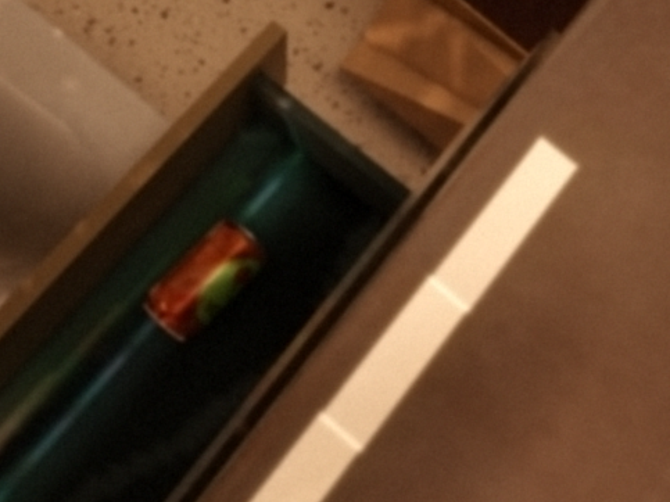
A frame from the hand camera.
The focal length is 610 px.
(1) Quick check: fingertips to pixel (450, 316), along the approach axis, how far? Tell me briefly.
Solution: 69 mm along the approach axis.
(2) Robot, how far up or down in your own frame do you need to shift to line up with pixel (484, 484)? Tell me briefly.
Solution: Just 30 mm down.
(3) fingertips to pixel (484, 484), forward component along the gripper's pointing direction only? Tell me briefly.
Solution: 63 mm along the approach axis.
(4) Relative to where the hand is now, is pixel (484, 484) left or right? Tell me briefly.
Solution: Right, no doubt.
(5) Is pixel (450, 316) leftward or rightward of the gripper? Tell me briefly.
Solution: Right!
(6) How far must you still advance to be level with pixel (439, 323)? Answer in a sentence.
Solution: It's 68 mm.
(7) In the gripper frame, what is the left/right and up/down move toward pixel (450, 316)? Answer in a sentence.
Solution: It's 20 mm right and 11 mm up in the gripper's frame.
